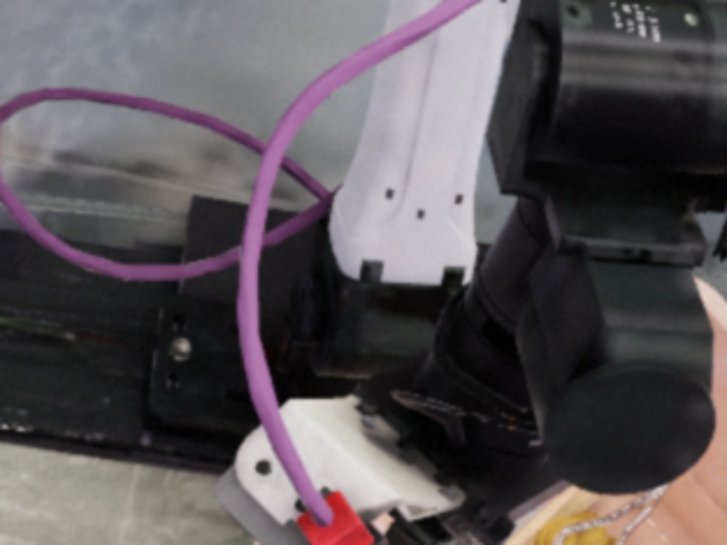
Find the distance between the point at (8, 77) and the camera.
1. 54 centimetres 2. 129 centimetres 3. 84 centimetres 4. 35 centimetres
2.
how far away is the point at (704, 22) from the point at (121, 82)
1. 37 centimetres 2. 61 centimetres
2.
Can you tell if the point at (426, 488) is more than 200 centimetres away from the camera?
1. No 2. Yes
1.
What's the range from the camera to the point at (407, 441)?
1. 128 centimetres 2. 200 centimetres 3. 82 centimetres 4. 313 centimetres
3.
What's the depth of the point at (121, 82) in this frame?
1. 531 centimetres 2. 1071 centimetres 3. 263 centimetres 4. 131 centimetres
4.
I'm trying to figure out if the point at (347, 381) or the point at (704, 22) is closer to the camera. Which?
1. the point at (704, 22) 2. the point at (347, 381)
1.
